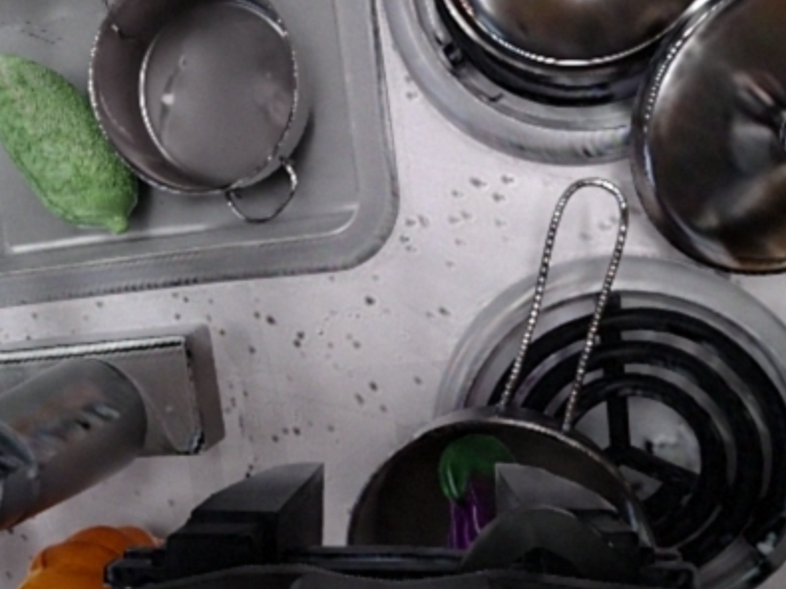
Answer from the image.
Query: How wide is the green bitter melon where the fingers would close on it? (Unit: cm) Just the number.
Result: 3.9
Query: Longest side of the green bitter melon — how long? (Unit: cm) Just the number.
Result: 9.3
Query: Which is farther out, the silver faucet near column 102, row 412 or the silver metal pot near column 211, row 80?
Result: silver metal pot
